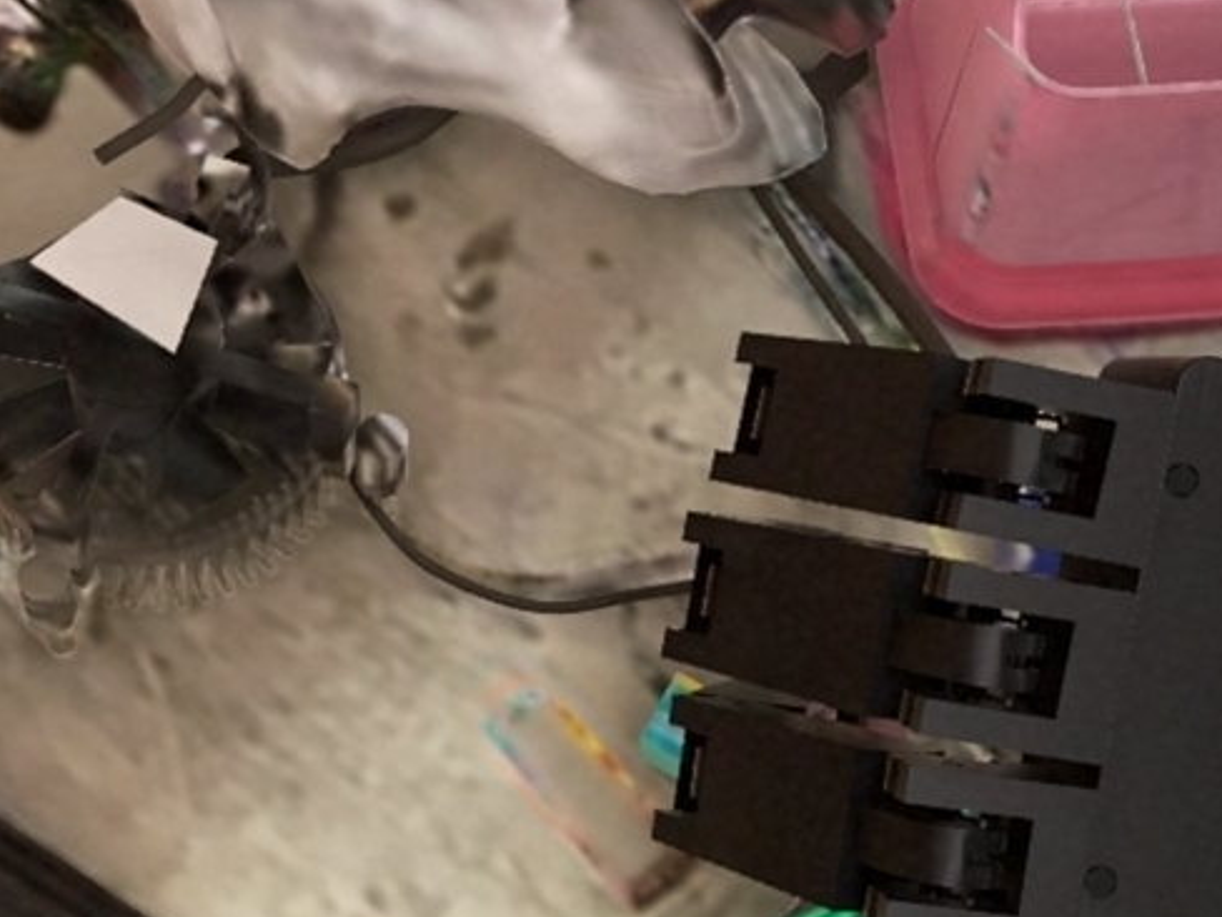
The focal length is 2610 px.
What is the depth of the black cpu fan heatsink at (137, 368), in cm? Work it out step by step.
Physical size ≈ 8.9 cm
Endpoints: (69, 233), (245, 581)
Apparent size = √((245 - 69)² + (581 - 233)²) = 390 px
Distance = focal length · physical size / apparent size = 2610 · 8.9 / 390 = 59.6 cm
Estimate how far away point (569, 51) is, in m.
0.617
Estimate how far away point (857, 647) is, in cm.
44.0
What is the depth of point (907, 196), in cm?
62.8
